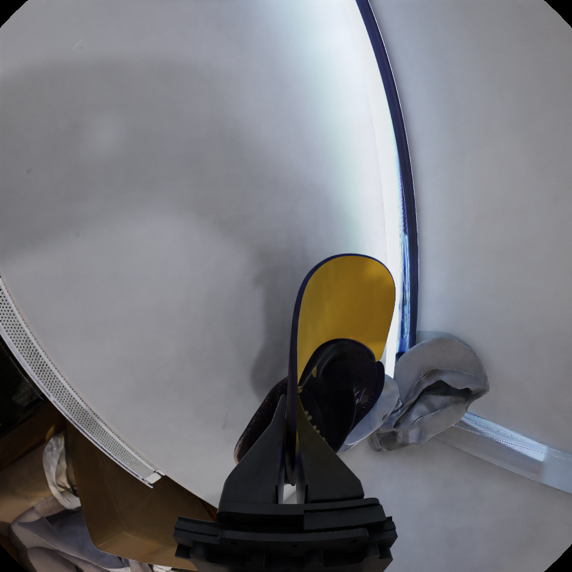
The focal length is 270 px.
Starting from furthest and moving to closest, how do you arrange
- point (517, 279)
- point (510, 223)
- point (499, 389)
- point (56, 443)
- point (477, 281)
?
point (56, 443), point (499, 389), point (477, 281), point (517, 279), point (510, 223)

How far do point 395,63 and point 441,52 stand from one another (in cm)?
6.2

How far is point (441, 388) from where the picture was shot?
17.07 inches

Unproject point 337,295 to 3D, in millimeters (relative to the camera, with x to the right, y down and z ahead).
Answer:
(38, 7, 193)

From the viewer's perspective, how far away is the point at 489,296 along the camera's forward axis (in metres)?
0.309

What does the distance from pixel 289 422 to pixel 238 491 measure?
0.154ft

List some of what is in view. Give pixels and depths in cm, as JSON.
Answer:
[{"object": "grey hat", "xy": [441, 405], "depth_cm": 40.0}]

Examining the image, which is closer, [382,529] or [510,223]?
[382,529]

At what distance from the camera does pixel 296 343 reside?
0.118m

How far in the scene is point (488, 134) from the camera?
197 millimetres

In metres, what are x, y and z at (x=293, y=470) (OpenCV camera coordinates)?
(0.004, 0.109, 0.131)

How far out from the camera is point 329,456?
0.321 feet

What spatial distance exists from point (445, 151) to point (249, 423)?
1.152ft

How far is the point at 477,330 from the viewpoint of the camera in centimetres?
35.6

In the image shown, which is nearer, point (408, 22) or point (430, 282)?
point (408, 22)

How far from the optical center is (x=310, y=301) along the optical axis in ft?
0.522

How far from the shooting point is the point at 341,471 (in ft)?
0.289

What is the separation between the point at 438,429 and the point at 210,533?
48.2cm
